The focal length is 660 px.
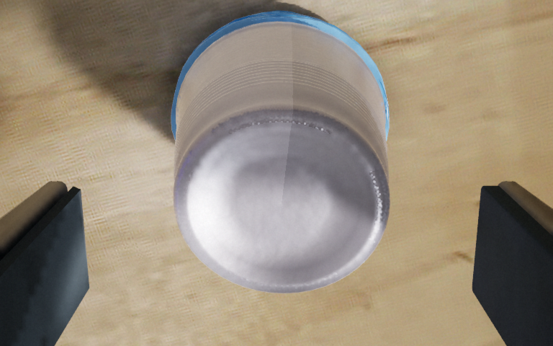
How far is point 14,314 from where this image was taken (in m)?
0.091

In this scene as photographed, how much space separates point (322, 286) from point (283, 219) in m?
0.017

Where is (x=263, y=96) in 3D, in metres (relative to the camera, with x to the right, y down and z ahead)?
(-0.003, -0.016, 0.141)

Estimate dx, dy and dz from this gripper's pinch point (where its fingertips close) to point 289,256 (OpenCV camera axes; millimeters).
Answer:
(2, 5, 16)

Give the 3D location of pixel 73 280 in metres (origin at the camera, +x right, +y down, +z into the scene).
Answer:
(-0.036, 0.019, 0.118)

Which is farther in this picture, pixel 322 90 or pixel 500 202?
pixel 322 90

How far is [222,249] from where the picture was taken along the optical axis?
14.1cm

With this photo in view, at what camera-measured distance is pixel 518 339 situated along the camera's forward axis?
104 mm

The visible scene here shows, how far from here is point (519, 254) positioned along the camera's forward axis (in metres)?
0.103

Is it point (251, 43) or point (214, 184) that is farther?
point (251, 43)

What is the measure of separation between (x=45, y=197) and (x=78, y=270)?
0.63 inches

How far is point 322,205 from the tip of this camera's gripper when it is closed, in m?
0.017

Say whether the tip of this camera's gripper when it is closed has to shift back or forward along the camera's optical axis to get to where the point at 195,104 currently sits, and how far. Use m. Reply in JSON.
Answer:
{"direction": "forward", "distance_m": 0.038}

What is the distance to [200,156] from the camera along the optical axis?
0.438 feet

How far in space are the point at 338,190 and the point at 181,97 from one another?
0.255 ft

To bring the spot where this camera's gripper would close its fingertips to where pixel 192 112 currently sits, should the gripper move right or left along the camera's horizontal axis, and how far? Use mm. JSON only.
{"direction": "left", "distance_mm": 21}

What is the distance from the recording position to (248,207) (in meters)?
0.139

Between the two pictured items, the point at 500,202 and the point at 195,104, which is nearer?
the point at 500,202

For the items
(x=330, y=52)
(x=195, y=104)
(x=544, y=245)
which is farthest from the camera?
(x=330, y=52)

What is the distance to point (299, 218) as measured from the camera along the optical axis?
139 mm

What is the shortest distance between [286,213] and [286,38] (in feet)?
0.234

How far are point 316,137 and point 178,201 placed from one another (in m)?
0.031

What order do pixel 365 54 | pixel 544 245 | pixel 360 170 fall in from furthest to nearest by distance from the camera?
pixel 365 54 → pixel 360 170 → pixel 544 245

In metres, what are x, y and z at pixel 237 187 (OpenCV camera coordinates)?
(-0.008, 0.003, 0.137)

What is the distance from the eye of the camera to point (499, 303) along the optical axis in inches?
4.42

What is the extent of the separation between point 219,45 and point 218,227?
8.2 cm

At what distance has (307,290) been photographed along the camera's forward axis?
14.2 centimetres
